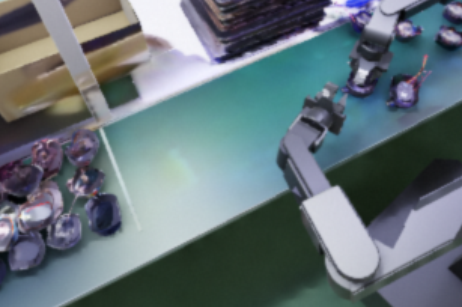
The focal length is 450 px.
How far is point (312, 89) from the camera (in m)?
1.291
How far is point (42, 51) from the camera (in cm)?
140.8
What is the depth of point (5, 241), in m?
1.019
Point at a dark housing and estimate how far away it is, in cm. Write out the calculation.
Position in the image: (98, 214)
Endpoints: (100, 194), (108, 236)
Apparent size = √((108 − 100)² + (236 − 194)²) = 43 px
Real size ≈ 10.0 cm
Distance = focal length × real size / apparent size = 450 × 10.0 / 43 = 104.7 cm
